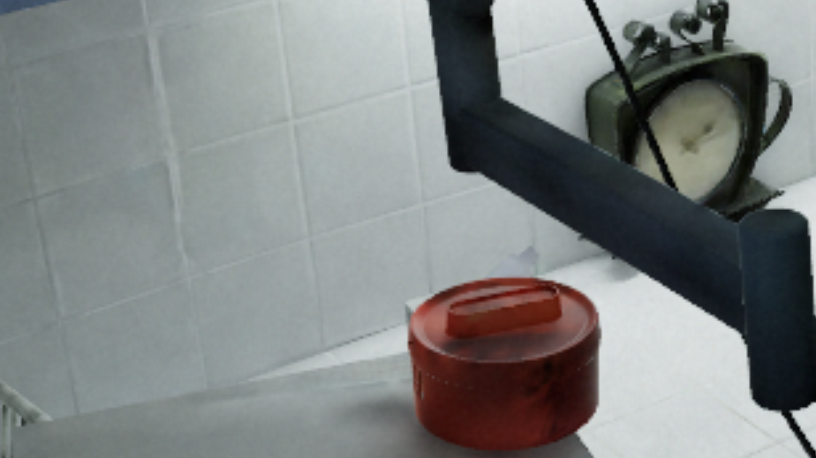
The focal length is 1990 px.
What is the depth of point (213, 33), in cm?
160.5
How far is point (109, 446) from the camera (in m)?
1.27
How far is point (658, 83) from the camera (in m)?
1.83
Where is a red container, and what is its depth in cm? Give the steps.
Pixel: (528, 332)
Edges: (411, 364), (598, 364)
Size in the image = 598 − 411 = 187 px
Real size ≈ 11.7 cm
Depth = focal length × real size / size in the image = 1990 × 11.7 / 187 = 124.5 cm
